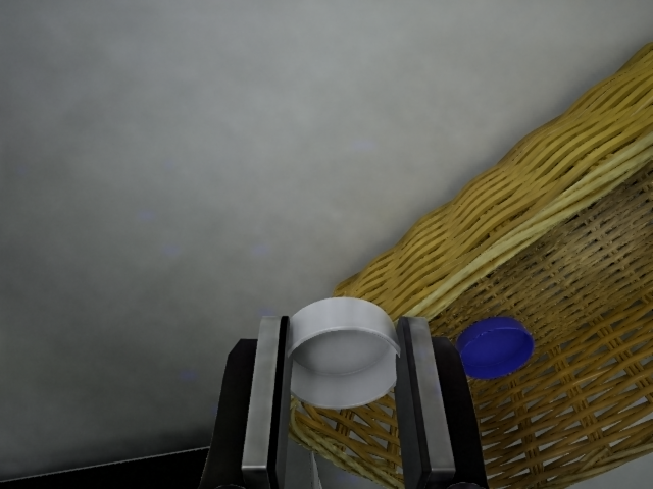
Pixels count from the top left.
### What's the distance from my viewpoint to the white cap near 327,373 in cm? Number only.
12.9

### The white cap near 327,373 width in cm? Number only.
2.8

### How far is the wicker basket from me, looking through this camera in cm? Number only.
15.6

